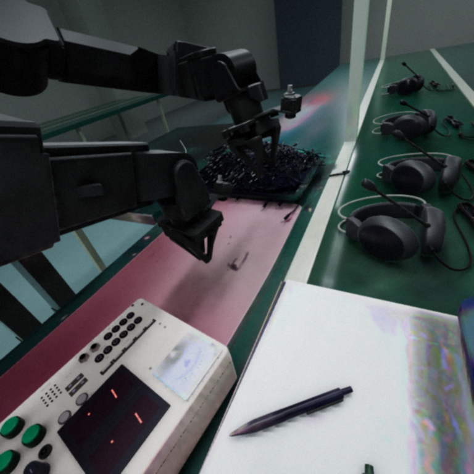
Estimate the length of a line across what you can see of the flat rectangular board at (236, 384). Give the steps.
Actual size ≈ 22.5 cm
Endpoints: (201, 466), (283, 281)
Apparent size = √((283 - 201)² + (466 - 281)²) = 202 px
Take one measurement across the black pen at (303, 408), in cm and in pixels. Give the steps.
Actual size ≈ 12.3 cm
Endpoints: (229, 436), (353, 390)
Apparent size = √((353 - 229)² + (436 - 390)²) = 132 px
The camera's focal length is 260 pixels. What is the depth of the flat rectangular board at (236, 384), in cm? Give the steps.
Depth = focal length · actual size / apparent size = 260 · 22.5 / 202 = 29.0 cm
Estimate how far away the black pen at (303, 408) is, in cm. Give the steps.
Depth = focal length · actual size / apparent size = 260 · 12.3 / 132 = 24.2 cm
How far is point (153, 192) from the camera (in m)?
0.33
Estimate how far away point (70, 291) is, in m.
0.67
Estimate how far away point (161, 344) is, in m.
0.32
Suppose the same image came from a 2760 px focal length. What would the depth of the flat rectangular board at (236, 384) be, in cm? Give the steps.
Depth = focal length · actual size / apparent size = 2760 · 22.5 / 202 = 307.4 cm
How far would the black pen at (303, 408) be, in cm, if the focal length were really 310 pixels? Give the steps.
Depth = focal length · actual size / apparent size = 310 · 12.3 / 132 = 28.9 cm
